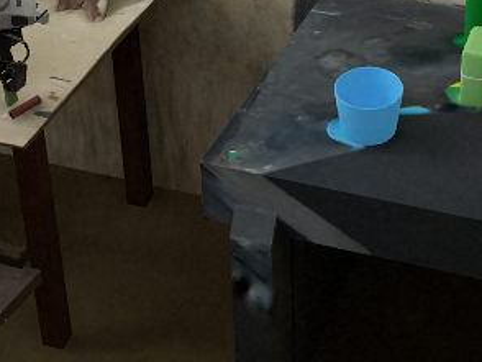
**Question:** Compared to 0.2 m, is the blue cup wider?
A. Yes
B. No
**Answer:** B

**Question:** Give me the range from the camera to the blue cup.
A. 1.45 m
B. 0.68 m
C. 3.11 m
**Answer:** C

